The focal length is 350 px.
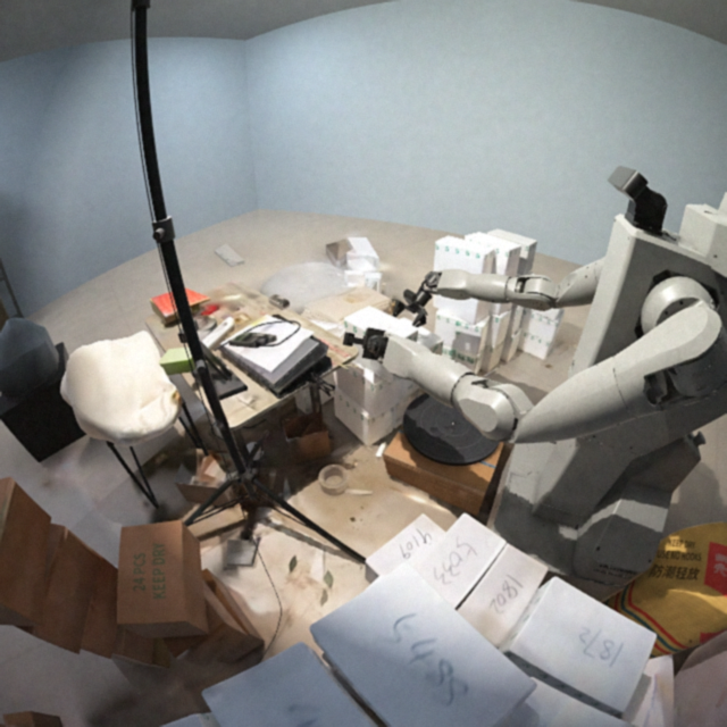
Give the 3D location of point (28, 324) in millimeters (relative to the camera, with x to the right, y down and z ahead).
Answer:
(-1668, -195, 1203)

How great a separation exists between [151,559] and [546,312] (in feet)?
6.82

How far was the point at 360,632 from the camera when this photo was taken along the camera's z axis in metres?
0.46

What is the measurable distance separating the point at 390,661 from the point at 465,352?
150.8cm

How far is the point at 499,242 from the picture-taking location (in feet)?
5.09

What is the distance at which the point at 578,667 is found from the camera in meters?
0.44

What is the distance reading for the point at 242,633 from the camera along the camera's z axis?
0.71 metres

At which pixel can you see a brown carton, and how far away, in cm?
(166, 596), 56.6 cm

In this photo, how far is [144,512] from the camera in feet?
3.88

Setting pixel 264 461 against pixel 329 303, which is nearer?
pixel 264 461

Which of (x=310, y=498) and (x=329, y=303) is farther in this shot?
(x=329, y=303)

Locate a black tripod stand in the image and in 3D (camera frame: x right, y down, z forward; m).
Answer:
(141,43), at (-0.400, -0.576, 0.359)

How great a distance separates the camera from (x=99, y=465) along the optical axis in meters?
1.35

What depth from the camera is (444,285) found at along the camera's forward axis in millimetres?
1276

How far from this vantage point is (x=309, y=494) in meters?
1.31

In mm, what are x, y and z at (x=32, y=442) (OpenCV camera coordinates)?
(-1723, 411, 1242)

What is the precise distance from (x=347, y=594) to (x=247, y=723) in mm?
709

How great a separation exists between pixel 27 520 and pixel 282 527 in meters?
0.89

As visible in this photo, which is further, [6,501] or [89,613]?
[89,613]
